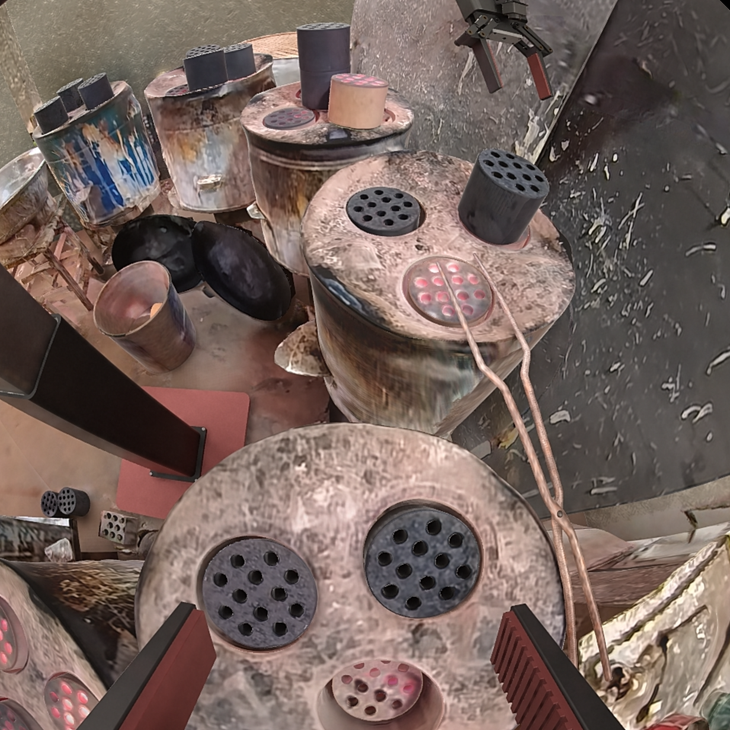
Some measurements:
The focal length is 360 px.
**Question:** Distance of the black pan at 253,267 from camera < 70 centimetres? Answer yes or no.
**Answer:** No.

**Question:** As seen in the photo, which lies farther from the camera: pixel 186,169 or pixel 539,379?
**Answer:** Pixel 186,169.

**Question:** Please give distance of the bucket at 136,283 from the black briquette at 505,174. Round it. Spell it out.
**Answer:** One hundred twenty-six centimetres.

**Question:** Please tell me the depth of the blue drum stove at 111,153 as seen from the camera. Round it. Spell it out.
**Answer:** Seventy-eight centimetres.

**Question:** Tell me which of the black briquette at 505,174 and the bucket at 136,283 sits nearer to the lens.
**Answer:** The black briquette.

